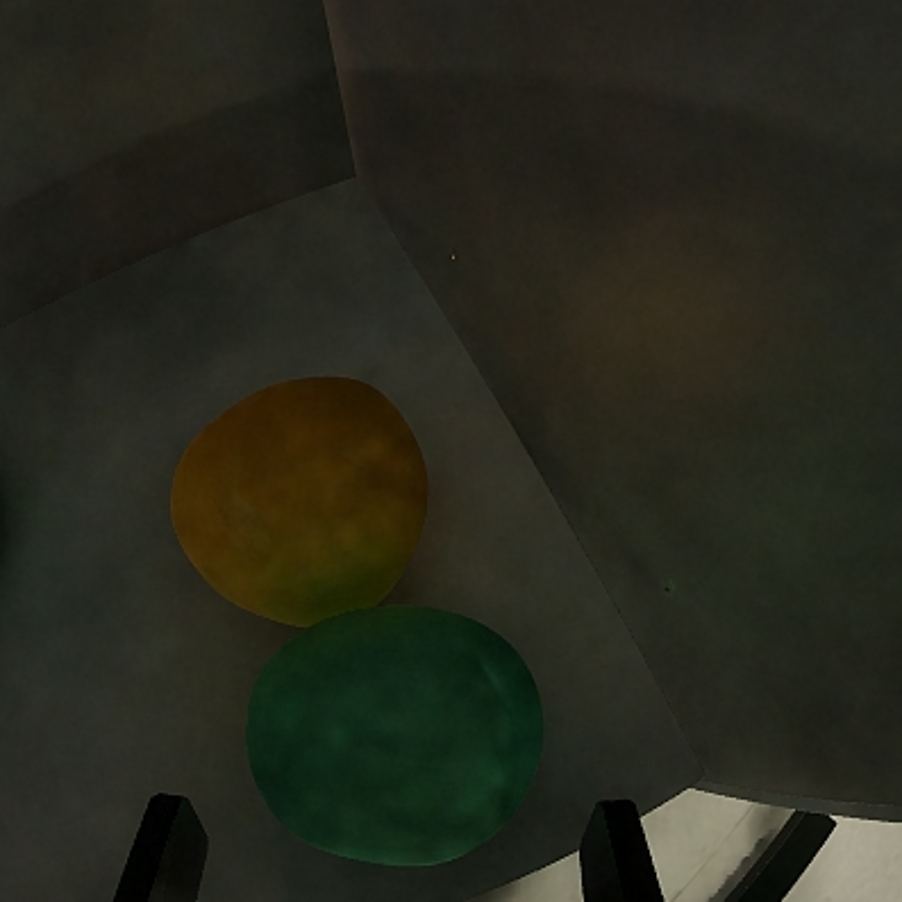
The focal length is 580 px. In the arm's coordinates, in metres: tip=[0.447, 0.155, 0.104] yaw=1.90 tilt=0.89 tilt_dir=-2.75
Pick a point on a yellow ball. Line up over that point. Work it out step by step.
Yellow ball: at (280, 480)
Spot straight below the gripper: (414, 778)
Error right in the picture ≈ -0.023 m
Error up in the picture ≈ 0.064 m
Picture right, in the arm's axes = (cos(yaw), sin(yaw)) = (cos(1.90), sin(1.90)) = (-0.323, 0.946)
Picture up, in the arm's axes = (-sin(yaw), cos(yaw)) = (-0.946, -0.323)
Move = error right × picture right + error up × picture up = -0.023 × (-0.323, 0.946) + 0.064 × (-0.946, -0.323) = (-0.053, -0.042) m
New position = tip + move = (0.447, 0.155) + (-0.053, -0.042) = (0.394, 0.113) m
Distance to move = √((-0.053)² + (-0.042)²) = 0.068 m
Lined up before the move (within 0.02 m)? 0.068 ≥ 0.02, so no
